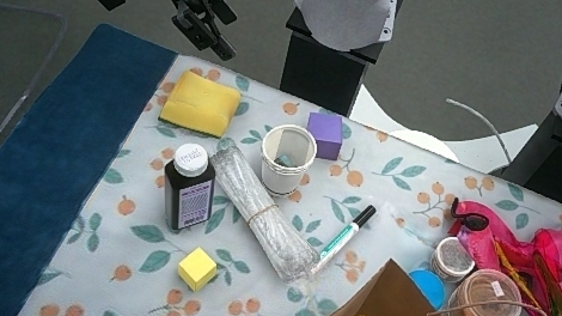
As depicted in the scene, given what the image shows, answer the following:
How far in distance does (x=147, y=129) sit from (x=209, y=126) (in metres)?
0.093

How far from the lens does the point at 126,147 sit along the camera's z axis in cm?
103.9

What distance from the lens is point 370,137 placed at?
1107 millimetres

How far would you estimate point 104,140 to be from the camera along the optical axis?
1.041 meters

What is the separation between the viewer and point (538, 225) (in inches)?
41.88

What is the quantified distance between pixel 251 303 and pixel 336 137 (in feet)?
0.902

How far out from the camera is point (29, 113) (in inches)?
41.27

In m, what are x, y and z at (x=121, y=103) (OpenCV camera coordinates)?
(-0.242, -0.084, 1.079)

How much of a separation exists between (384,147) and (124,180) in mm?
399

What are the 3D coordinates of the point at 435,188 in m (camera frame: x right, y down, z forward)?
(0.244, 0.048, 1.075)

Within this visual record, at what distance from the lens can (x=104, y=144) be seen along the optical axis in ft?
3.406

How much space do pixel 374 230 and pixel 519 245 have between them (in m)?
0.210

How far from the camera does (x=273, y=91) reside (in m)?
1.129

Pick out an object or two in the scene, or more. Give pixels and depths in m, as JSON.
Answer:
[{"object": "dark bottle", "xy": [189, 204], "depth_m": 0.920}, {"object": "white paper cup", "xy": [273, 183], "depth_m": 0.995}, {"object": "yellow sponge", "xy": [188, 109], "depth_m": 1.047}]

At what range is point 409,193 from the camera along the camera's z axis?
3.491ft

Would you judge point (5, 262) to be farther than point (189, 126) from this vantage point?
No

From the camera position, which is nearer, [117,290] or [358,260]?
[117,290]

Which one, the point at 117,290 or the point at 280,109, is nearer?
the point at 117,290
